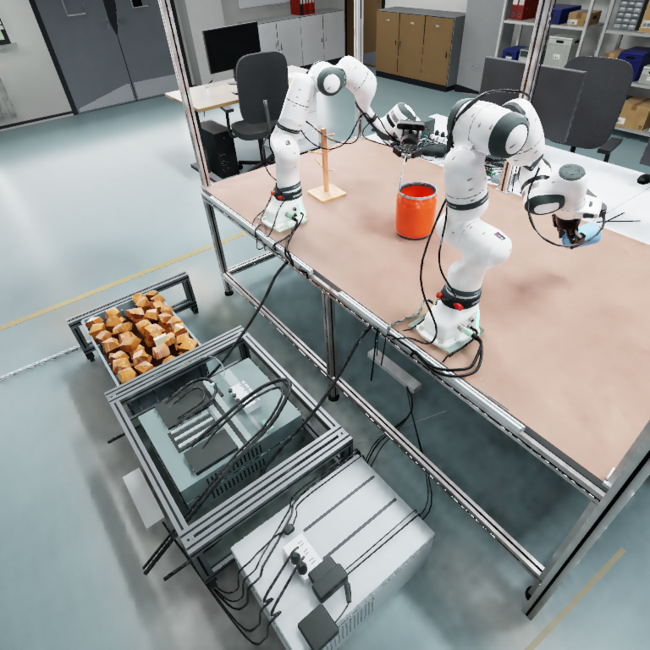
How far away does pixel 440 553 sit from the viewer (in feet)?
5.691

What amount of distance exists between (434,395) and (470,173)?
1412 mm

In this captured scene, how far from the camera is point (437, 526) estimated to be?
5.949ft

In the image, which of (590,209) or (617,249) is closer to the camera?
(590,209)

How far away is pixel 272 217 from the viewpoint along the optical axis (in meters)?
2.130

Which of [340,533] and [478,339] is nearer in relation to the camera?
[478,339]

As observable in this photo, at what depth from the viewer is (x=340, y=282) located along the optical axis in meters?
1.811

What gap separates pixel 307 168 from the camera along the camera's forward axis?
270.6 centimetres

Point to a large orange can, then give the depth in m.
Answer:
(412, 226), 1.965 m

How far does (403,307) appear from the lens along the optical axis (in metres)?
1.671

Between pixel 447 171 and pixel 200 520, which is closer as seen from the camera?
pixel 447 171

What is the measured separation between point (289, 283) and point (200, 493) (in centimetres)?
169.3

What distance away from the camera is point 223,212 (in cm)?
243.9

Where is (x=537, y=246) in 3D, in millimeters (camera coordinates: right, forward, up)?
(916, 1938, 338)

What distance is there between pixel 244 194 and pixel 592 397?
6.326ft

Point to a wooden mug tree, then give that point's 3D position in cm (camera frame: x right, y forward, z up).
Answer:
(327, 195), at (1.1, 237.7, 68.8)

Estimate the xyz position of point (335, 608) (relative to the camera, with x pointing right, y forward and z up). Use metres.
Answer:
(0.033, 1.380, -0.874)

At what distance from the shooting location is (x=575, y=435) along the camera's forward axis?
4.020ft

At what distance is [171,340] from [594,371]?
1.823 metres
